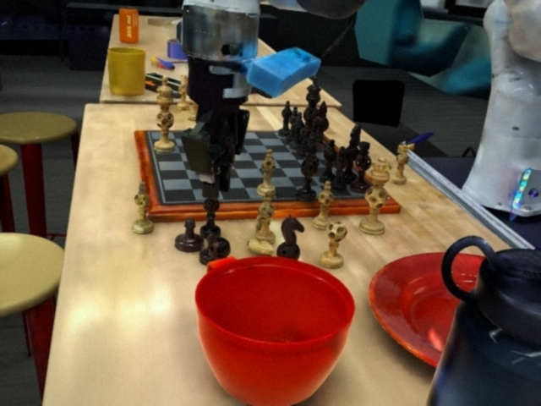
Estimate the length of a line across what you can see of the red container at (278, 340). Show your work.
True span ≈ 12.4 cm
Edges: (197, 331), (349, 331)
Span in pixels = 349 − 197 = 152 px
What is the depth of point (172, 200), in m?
0.822
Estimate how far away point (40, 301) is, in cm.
117.6
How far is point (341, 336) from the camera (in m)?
0.479
